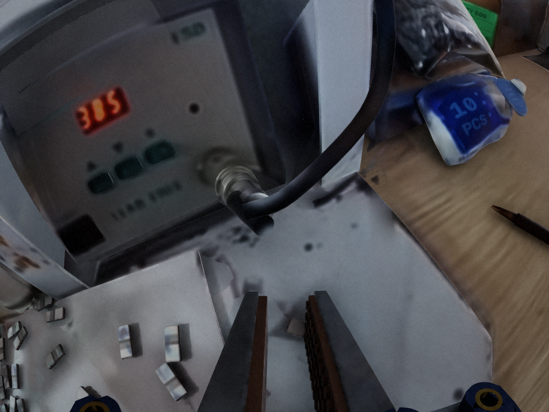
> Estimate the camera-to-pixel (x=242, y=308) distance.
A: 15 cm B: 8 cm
B
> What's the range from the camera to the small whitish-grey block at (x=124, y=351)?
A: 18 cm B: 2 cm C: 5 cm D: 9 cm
D
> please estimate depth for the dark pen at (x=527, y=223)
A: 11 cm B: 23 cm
A
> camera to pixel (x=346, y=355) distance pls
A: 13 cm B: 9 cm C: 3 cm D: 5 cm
D
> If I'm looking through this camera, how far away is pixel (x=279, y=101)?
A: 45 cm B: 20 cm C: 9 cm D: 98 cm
B
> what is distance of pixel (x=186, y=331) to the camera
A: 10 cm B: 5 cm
A
